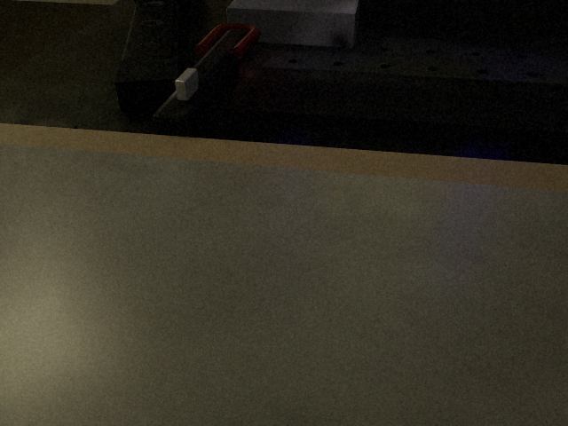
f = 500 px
> Distance between the spot at <478, 186> and the spot at <562, 20> please
Report lengths in centimetres. Tell me briefly.
The distance is about 17.6 centimetres.
> I need to know: is the spot at <562, 20> nearer the camera than the spot at <55, 221> is?
No.
> Is the spot at <400, 62> or is the spot at <485, 188> the farther one from the camera? Tell me briefly.
The spot at <400, 62> sits farther back.
> Can you tell how far the spot at <482, 418> is from the camera, in centimetres? Tell me briefly.
The spot at <482, 418> sits about 11.2 centimetres away.
> How far does the camera sit from the spot at <511, 344>, in centimetres? Tell me briefly.
12.8 centimetres or so.
> distance from camera to the spot at <478, 186>, in centimetres? Tell me briefly.
Roughly 18.2 centimetres from the viewpoint.
